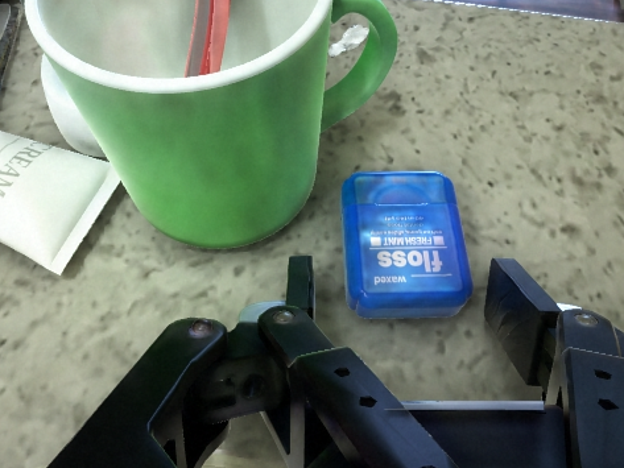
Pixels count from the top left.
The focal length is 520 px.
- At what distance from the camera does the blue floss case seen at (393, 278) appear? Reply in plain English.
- The z-distance from the camera to the blue floss case seen at (393, 278) is 16.7 centimetres.
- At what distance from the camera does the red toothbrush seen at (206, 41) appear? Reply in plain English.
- The z-distance from the camera to the red toothbrush seen at (206, 41) is 15.4 centimetres.
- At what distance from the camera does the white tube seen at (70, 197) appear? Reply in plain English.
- The z-distance from the camera to the white tube seen at (70, 197) is 18.5 centimetres.
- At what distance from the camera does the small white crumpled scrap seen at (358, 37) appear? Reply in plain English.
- The z-distance from the camera to the small white crumpled scrap seen at (358, 37) is 24.1 centimetres.
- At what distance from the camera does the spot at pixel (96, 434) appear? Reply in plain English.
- The z-distance from the camera to the spot at pixel (96, 434) is 8.5 centimetres.
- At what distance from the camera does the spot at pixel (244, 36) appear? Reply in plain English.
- The z-distance from the camera to the spot at pixel (244, 36) is 18.5 centimetres.
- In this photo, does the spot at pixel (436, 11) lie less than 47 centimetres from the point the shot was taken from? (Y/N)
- Y
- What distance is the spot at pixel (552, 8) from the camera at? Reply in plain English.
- The range from the camera to the spot at pixel (552, 8) is 154.8 centimetres.
